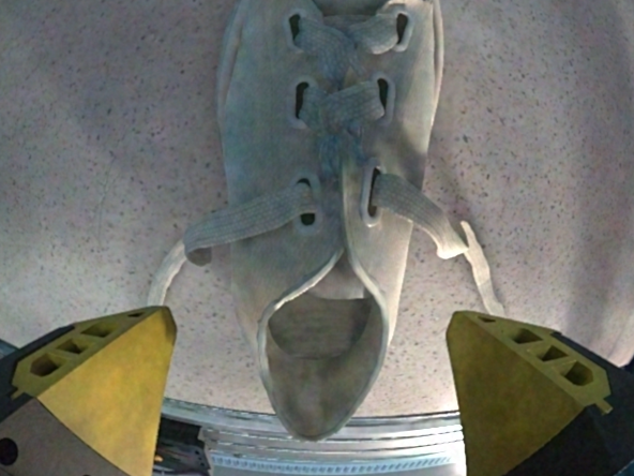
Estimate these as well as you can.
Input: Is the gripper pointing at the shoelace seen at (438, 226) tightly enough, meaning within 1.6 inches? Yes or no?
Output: No.
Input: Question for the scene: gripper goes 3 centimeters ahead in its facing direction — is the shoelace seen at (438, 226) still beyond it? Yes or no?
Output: No.
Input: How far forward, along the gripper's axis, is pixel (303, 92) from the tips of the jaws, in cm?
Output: 2.7 centimeters.
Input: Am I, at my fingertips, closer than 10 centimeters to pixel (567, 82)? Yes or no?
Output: No.
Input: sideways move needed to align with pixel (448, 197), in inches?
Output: 3.3 inches right.
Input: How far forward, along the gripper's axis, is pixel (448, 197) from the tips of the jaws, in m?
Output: 0.086 meters.
